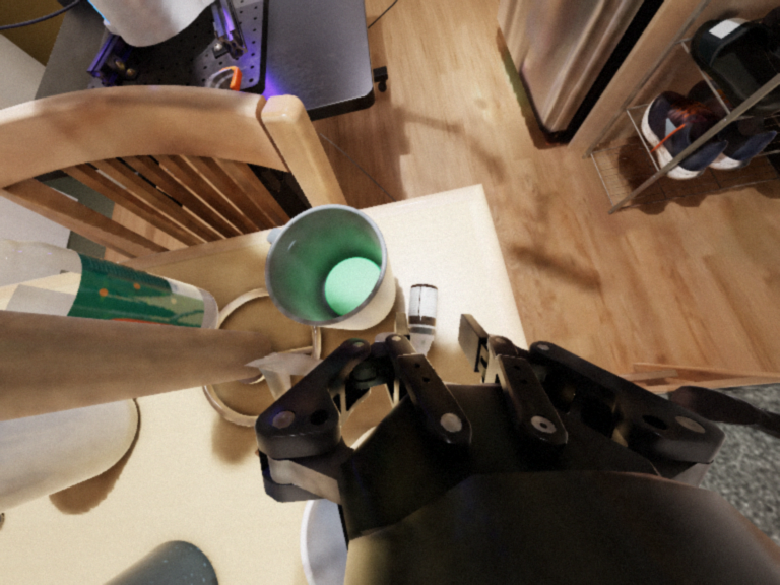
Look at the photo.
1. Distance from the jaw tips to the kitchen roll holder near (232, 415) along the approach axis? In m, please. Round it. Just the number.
0.03
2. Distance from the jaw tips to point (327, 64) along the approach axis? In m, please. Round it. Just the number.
0.26
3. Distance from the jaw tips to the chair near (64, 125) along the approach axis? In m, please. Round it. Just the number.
0.14
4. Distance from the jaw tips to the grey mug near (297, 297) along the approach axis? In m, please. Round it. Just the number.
0.03
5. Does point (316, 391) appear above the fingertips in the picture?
no
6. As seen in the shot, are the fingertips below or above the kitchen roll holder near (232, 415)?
above
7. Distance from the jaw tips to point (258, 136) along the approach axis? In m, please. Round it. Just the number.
0.09
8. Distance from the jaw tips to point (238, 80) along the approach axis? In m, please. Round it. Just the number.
0.24
